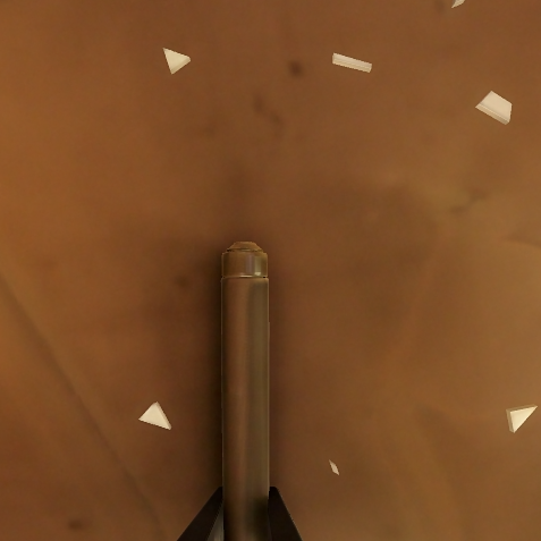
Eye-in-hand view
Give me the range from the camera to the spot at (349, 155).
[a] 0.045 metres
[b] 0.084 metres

b

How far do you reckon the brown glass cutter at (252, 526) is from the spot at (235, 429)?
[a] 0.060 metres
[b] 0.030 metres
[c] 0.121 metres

b

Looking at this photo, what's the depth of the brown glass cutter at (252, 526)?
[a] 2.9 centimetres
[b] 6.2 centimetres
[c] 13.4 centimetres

b

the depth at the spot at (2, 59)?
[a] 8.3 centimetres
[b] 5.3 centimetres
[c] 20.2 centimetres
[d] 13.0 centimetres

a

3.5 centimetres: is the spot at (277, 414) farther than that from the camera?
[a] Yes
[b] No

a

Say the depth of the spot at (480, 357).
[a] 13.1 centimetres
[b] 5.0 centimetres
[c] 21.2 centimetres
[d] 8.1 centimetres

d

